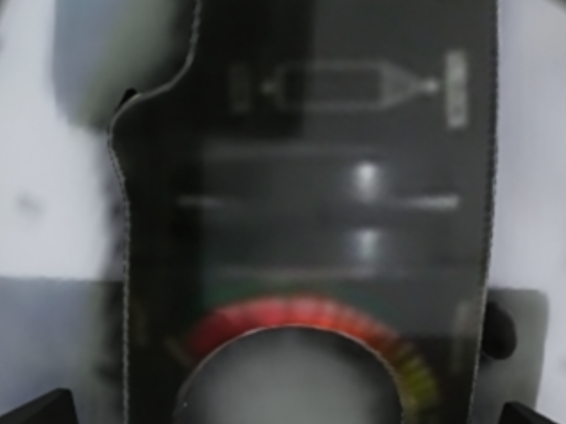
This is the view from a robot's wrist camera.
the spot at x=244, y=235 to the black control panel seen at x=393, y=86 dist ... 3.5 centimetres
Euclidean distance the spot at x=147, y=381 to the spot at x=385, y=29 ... 7.4 centimetres
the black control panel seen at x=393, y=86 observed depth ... 9.5 centimetres
